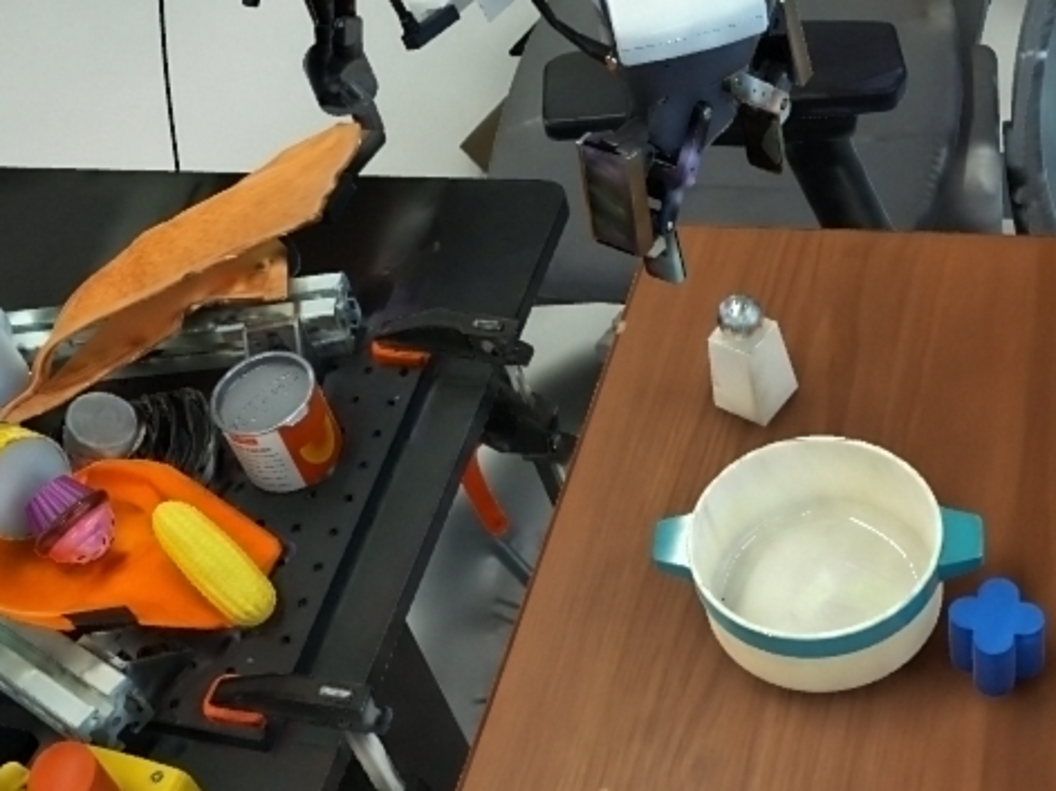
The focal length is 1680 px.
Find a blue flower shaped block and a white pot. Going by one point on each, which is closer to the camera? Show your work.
Blue flower shaped block: at (1007, 637), depth ~ 79.2 cm
White pot: at (823, 556), depth ~ 89.3 cm
Compare the depths: 79.2 < 89.3
Closer to the camera: blue flower shaped block
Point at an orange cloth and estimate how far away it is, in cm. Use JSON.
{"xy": [227, 249], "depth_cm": 106.8}
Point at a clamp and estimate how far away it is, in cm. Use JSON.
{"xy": [512, 408], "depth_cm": 107.2}
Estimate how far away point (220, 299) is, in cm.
105.9
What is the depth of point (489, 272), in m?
1.126
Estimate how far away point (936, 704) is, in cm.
82.2
